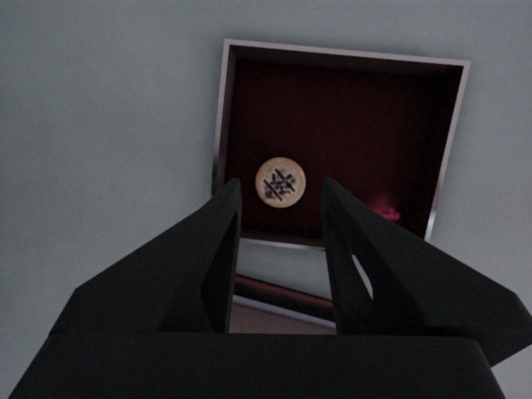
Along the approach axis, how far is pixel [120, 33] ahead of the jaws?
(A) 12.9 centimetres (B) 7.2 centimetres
(B) 7.2 centimetres
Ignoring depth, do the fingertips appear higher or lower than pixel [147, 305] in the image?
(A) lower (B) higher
(B) higher
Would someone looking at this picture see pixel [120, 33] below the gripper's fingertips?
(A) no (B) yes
(A) no
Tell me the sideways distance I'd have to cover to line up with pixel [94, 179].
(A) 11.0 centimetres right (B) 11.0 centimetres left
(B) 11.0 centimetres left
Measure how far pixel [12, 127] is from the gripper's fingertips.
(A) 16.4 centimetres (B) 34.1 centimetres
(A) 16.4 centimetres
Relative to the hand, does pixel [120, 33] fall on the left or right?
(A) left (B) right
(A) left
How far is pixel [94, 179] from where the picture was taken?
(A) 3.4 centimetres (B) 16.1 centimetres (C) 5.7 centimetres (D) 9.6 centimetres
(B) 16.1 centimetres
